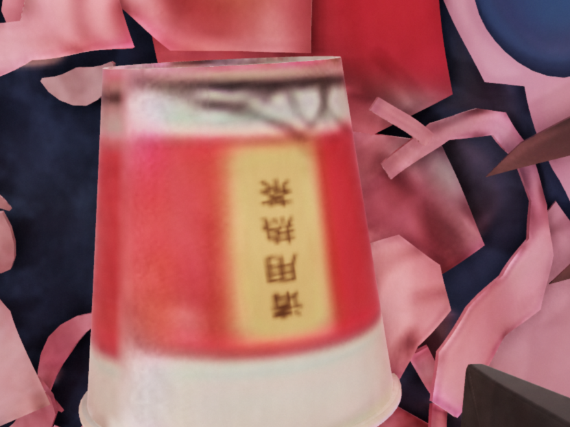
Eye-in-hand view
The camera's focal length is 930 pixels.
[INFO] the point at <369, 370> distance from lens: 0.210 m
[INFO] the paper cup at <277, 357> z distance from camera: 0.194 m
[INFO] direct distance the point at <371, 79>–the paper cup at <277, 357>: 0.083 m
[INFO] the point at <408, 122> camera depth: 0.234 m
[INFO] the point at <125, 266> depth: 0.198 m
